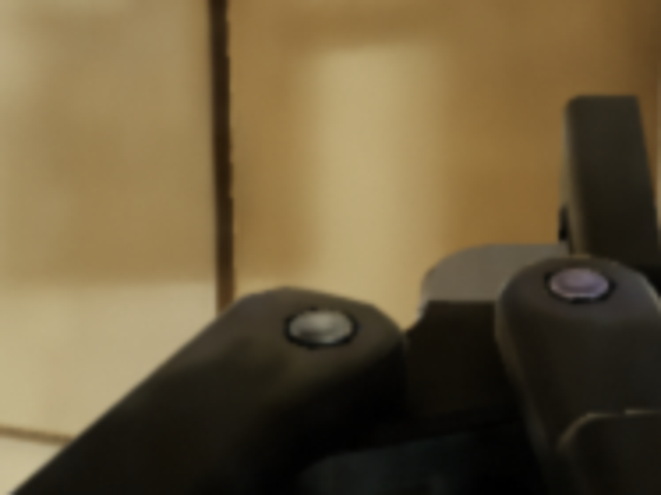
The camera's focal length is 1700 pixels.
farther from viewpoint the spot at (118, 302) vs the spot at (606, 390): spot at (118, 302)
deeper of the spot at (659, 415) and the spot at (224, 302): spot at (224, 302)
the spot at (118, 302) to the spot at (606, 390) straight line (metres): 0.17
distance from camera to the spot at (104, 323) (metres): 0.27
